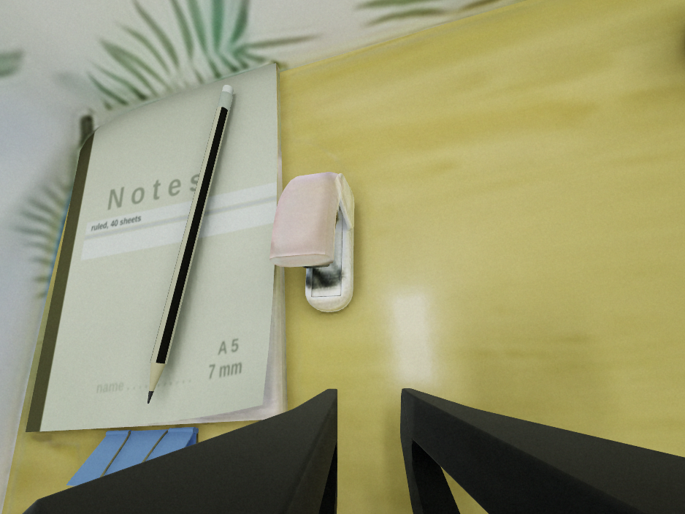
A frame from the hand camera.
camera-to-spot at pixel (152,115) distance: 25.0 cm
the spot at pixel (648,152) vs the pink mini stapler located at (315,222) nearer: the pink mini stapler located at (315,222)
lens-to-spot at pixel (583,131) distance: 17.0 cm
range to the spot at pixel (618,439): 12.9 cm
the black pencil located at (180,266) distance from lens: 18.5 cm
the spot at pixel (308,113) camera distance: 22.0 cm
